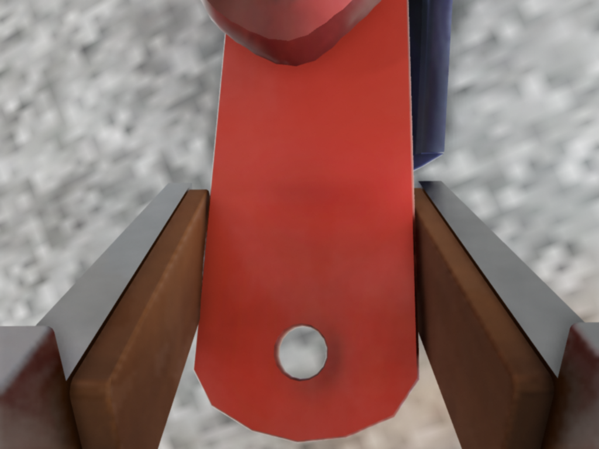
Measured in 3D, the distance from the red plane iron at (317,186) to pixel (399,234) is 1.4 centimeters.
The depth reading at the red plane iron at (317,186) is 7.4 centimeters.
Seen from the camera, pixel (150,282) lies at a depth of 5.2 centimeters.
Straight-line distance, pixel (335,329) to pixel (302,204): 1.9 centimeters.
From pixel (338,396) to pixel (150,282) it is 2.9 centimeters.
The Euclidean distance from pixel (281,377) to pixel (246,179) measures 3.0 centimeters.
